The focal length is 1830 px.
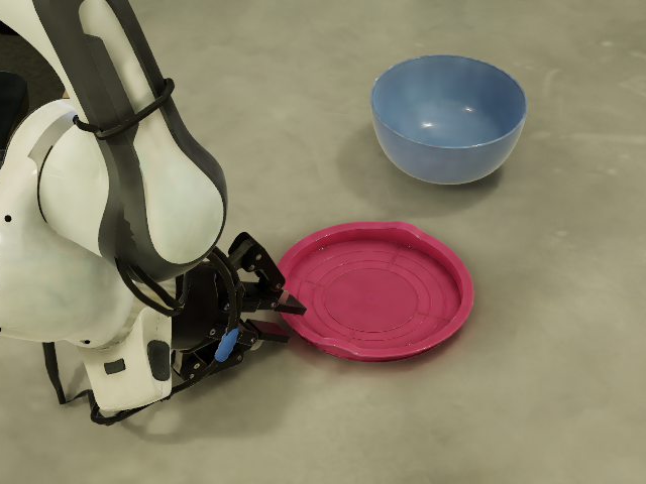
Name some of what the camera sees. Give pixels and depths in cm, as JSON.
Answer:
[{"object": "blue bowl", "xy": [450, 126], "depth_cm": 178.7}]

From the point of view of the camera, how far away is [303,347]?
5.133 feet

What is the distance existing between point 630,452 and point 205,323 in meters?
0.362

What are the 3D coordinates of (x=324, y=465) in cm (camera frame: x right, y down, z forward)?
(0.1, 17.9, 146.3)

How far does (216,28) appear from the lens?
6.313ft

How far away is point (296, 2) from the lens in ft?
6.449

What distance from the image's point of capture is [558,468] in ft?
4.812

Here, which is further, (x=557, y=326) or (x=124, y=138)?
(x=557, y=326)

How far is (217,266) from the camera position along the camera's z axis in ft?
4.593

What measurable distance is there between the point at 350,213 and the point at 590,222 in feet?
0.735

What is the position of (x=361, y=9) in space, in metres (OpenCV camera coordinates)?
(0.042, -0.250, 1.959)

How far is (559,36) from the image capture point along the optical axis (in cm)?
193.0

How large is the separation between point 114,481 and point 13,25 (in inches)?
16.64

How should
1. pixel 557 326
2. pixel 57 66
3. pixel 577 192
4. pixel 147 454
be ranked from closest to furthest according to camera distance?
pixel 57 66 < pixel 147 454 < pixel 557 326 < pixel 577 192

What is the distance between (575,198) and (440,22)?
1.022 feet

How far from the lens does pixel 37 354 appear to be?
1550mm

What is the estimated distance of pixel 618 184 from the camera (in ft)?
5.723
